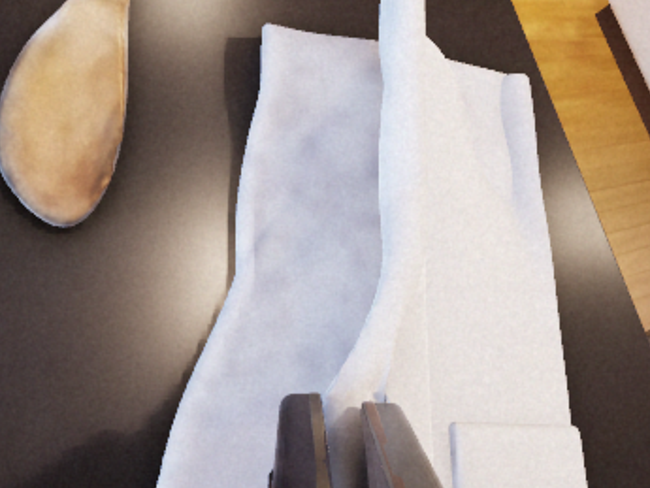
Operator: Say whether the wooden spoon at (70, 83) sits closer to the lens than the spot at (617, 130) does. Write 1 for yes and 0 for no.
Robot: 1
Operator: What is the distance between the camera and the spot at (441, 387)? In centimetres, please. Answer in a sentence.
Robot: Relative to the camera, the spot at (441, 387) sits at a depth of 16.9 cm.
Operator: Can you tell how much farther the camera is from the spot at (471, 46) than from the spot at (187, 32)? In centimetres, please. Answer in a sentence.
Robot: From the camera, the spot at (471, 46) is more distant than the spot at (187, 32) by 5.6 cm.
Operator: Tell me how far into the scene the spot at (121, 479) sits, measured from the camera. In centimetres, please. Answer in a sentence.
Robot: From the lens, the spot at (121, 479) is about 15.8 cm away.
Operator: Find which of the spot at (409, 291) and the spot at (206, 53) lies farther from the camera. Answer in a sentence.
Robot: Of the two, the spot at (409, 291) and the spot at (206, 53), the farther is the spot at (206, 53).
